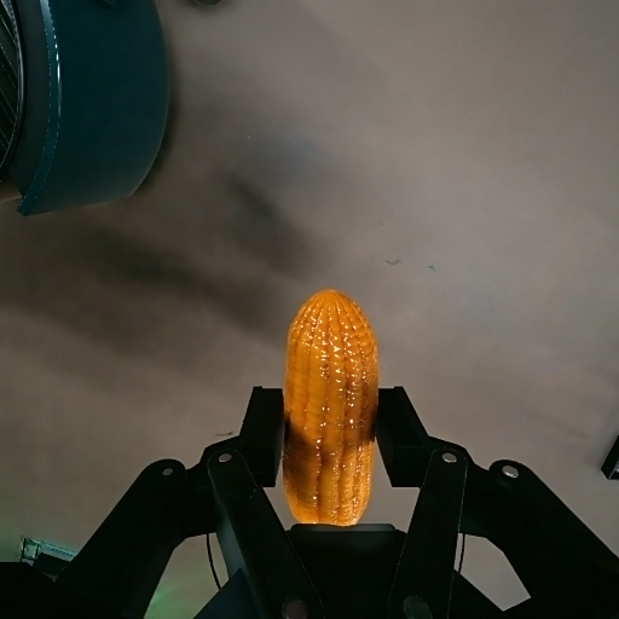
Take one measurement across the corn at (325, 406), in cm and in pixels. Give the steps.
Actual span ~ 4.1 cm
Opposite edges: (284, 405), (377, 408)
Span in pixels = sqrt((377 - 284)**2 + (408 - 405)**2) = 93 px
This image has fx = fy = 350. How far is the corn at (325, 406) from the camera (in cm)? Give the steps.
Distance from the camera = focal length * actual span / span in pixels = 350 * 4.1 / 93 = 15.4 cm
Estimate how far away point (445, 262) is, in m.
0.31
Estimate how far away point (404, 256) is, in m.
0.31
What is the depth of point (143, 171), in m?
0.25
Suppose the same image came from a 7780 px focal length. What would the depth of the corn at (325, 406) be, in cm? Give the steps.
Distance from the camera = focal length * actual span / span in pixels = 7780 * 4.1 / 93 = 343.0 cm
